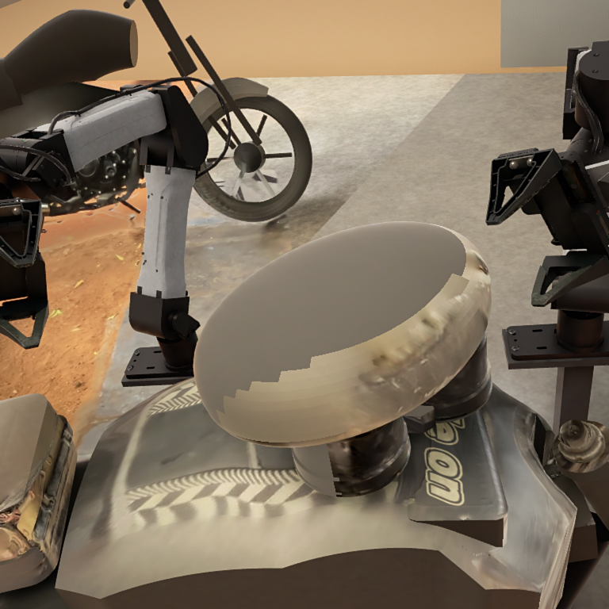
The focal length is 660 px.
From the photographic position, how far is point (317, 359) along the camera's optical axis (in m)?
0.471

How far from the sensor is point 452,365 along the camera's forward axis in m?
0.510

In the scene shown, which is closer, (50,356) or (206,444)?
(206,444)

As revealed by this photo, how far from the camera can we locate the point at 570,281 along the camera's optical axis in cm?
62.4

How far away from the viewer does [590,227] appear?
0.620 meters

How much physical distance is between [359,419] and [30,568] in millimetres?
392

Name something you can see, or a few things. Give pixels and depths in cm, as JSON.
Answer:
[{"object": "stepped metal cylinder", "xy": [595, 438], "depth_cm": 61.3}]

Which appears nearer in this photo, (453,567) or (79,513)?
(453,567)

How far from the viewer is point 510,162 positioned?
0.614 m

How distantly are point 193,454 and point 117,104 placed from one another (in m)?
0.489

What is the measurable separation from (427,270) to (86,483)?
0.425 m

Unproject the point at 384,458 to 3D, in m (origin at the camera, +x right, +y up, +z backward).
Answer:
(0.064, -0.123, -0.522)

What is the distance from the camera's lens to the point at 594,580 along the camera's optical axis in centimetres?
146.5

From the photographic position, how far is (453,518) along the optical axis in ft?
1.762

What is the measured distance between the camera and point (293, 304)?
518 mm

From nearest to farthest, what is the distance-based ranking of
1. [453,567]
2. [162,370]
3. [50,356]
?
[453,567], [162,370], [50,356]

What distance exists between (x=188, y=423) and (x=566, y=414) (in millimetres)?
651

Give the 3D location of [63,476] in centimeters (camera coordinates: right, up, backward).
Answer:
(-26.6, -18.9, -72.4)
